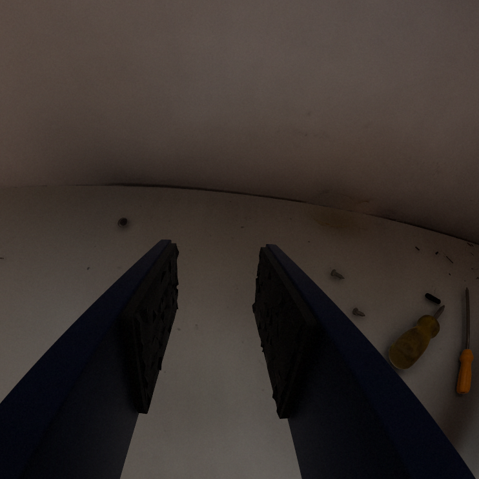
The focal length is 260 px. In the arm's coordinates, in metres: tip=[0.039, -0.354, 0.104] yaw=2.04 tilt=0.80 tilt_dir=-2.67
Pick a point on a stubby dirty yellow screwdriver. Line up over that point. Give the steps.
Stubby dirty yellow screwdriver: pixel (399, 356)
Going straight down, the gripper lands at: (212, 342)
Offset right in the picture ~ 0.158 m
Offset up in the picture ~ -0.021 m
Picture right, in the arm's axes = (cos(yaw), sin(yaw)) = (cos(2.04), sin(2.04)) = (-0.452, 0.892)
Picture up, in the arm's axes = (-sin(yaw), cos(yaw)) = (-0.892, -0.452)
Move = offset right * picture right + offset up * picture up = 0.158 * (-0.452, 0.892) + (-0.021) * (-0.892, -0.452) = (-0.053, 0.150) m
Goal = tip + move = (0.039, -0.354) + (-0.053, 0.150) = (-0.014, -0.204) m
Distance to move = sqrt((-0.053)**2 + 0.150**2) = 0.159 m
Already lined up (within 0.02 m)? 0.159 >= 0.02, so no
